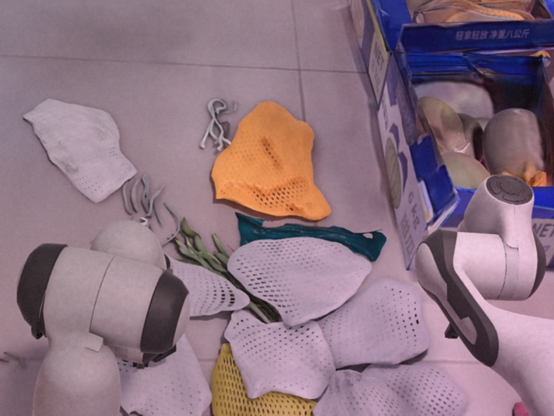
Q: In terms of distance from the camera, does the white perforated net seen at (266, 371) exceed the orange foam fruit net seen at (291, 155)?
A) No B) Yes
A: A
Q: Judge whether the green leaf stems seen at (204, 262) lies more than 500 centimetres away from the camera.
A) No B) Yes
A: A
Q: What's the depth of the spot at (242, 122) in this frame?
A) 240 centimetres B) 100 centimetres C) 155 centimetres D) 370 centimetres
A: A
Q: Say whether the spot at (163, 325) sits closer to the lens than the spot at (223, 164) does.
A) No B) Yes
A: B
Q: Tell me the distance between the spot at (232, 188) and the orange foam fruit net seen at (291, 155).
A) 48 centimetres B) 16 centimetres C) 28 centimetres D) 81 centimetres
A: B
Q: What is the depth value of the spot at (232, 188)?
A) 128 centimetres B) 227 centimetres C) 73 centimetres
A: B
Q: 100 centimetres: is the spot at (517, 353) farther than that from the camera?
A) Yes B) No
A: A
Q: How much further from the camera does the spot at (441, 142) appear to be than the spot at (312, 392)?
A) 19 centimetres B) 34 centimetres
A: B
